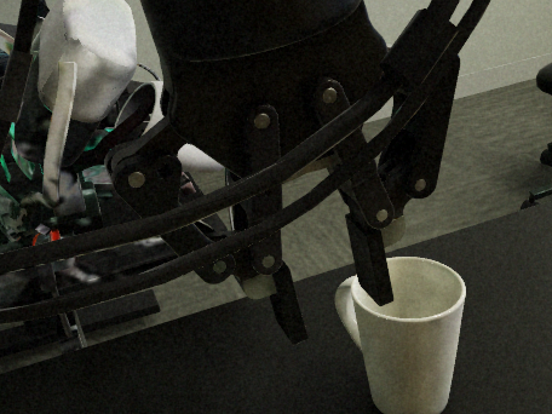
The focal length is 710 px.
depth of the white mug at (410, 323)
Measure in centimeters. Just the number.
49.2

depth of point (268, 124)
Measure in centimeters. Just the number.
24.3

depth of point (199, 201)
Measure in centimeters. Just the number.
18.4

